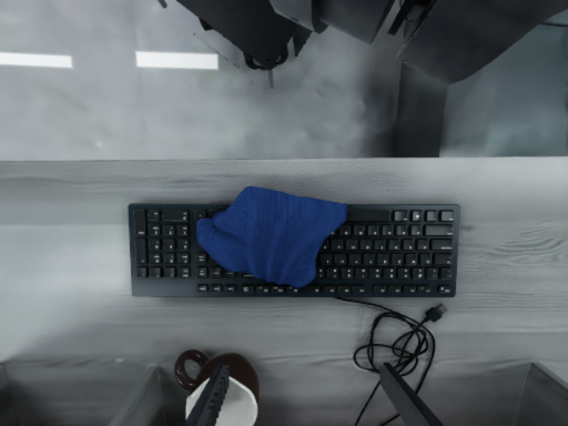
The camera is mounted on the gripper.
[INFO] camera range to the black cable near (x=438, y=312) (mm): 325
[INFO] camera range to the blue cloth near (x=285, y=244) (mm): 275
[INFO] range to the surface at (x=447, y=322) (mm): 336
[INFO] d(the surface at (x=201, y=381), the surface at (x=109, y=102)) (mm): 1177
